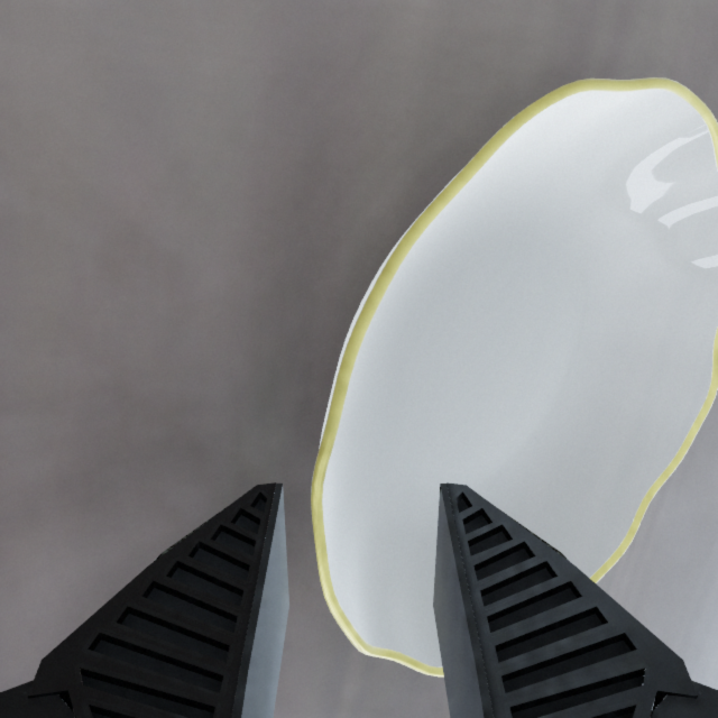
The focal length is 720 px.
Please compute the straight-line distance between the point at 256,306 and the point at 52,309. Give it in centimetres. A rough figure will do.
4 cm
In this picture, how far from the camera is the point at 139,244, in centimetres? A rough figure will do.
13 cm
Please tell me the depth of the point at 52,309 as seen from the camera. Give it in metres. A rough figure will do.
0.12 m
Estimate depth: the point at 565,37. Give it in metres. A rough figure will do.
0.18 m
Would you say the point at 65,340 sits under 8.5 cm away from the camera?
no
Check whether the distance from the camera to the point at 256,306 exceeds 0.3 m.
no
